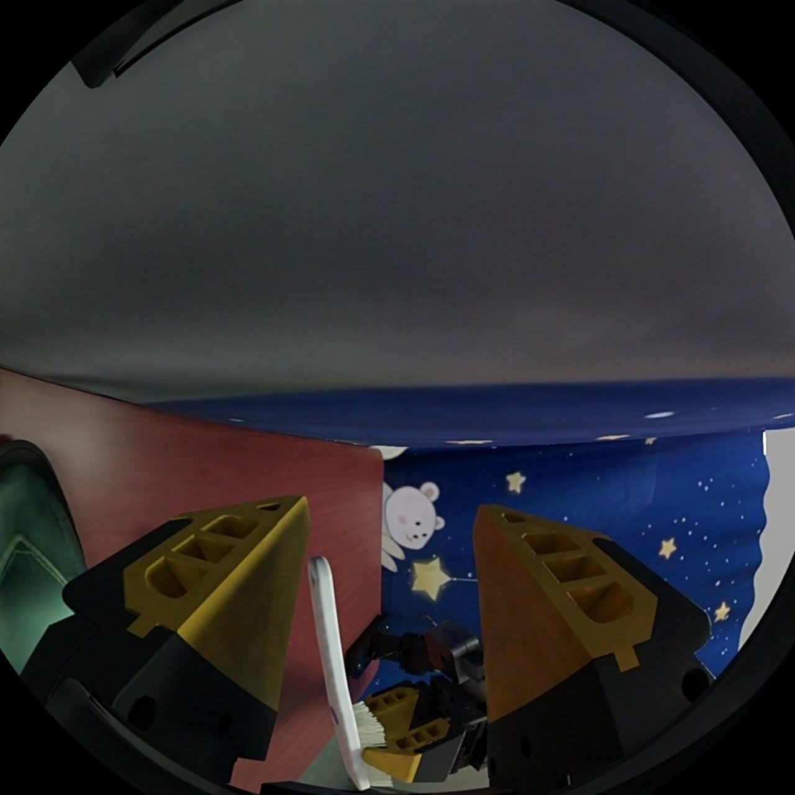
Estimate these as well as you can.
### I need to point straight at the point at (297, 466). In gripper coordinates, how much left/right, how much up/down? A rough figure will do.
left: 13 cm; down: 18 cm

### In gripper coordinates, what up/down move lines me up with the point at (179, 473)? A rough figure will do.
down: 8 cm

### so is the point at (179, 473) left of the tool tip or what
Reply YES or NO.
YES

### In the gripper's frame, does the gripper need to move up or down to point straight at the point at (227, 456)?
down

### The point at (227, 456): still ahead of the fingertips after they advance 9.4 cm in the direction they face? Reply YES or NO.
YES

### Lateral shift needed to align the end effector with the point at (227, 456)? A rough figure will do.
left: 16 cm

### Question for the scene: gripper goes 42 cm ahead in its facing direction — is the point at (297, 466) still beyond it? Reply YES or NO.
NO

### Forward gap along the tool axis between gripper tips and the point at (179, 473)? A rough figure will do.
10 cm

